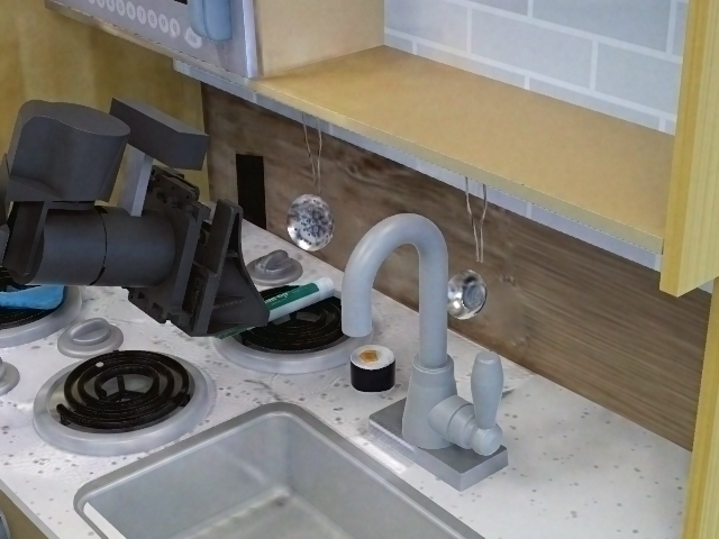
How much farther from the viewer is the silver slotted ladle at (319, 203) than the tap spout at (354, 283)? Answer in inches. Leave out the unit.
12.1
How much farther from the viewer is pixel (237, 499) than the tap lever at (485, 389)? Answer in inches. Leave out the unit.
4.9
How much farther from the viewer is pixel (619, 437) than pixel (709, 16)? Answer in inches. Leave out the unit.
12.7
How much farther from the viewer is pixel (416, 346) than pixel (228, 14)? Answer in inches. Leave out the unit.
5.5
